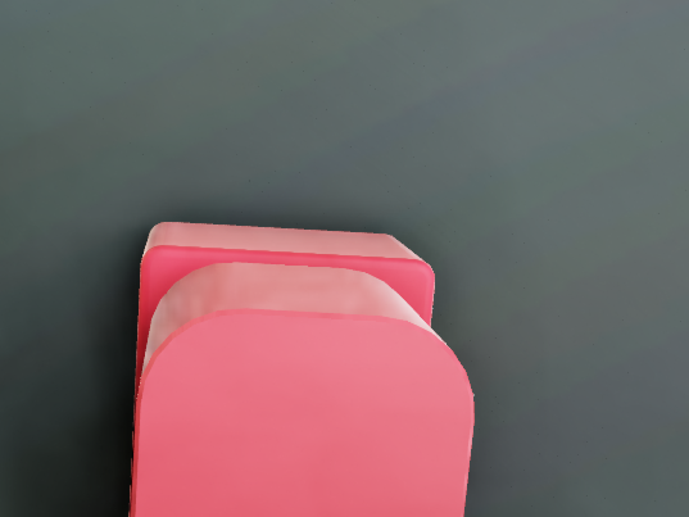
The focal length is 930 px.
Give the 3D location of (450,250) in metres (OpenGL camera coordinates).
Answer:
(0.013, 0.001, -0.120)

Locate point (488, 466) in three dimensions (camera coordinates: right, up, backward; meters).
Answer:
(0.018, -0.027, -0.127)

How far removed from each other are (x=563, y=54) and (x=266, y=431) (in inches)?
2.51

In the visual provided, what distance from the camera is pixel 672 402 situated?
0.13 metres

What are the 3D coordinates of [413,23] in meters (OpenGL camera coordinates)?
(0.008, 0.028, -0.114)

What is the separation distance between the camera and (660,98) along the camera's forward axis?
121 millimetres

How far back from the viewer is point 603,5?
0.385ft

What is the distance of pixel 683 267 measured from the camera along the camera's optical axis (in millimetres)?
125

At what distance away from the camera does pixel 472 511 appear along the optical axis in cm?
12.8

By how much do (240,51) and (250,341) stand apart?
4.6cm

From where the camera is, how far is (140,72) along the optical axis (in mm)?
110

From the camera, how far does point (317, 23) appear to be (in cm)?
11.2

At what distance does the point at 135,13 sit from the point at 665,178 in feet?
0.22

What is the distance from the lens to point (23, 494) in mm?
118

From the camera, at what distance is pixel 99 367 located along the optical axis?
11.6 centimetres
